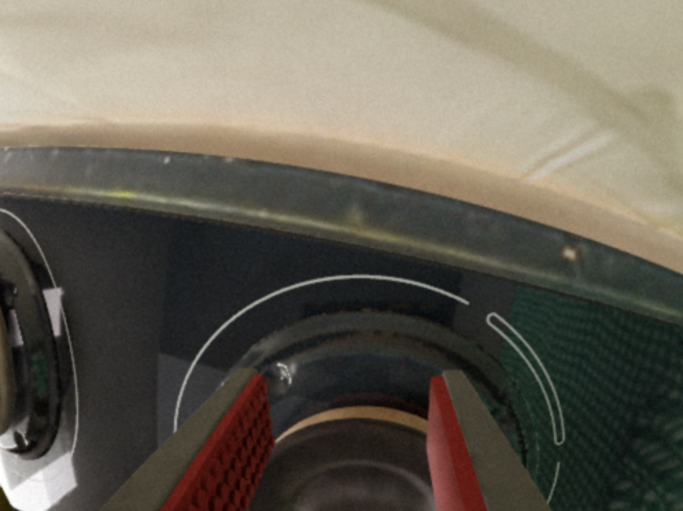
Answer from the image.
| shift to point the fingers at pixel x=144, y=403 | 109 millimetres to the left, 37 millimetres down. |
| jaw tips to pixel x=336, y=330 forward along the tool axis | 59 millimetres. |
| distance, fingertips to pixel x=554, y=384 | 106 millimetres. |
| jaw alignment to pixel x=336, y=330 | 10 millimetres to the left, 2 millimetres up. |
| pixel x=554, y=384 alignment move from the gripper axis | 84 millimetres to the right, 24 millimetres down. |
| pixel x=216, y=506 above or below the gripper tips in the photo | Below. |
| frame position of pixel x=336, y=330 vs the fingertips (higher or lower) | Higher. |
